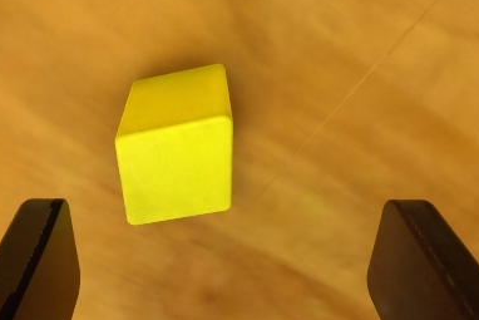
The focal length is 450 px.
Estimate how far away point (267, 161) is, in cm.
15.2
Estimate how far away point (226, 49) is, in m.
0.133
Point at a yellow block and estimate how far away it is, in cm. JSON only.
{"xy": [196, 136], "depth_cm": 10.8}
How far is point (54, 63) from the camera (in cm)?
13.6
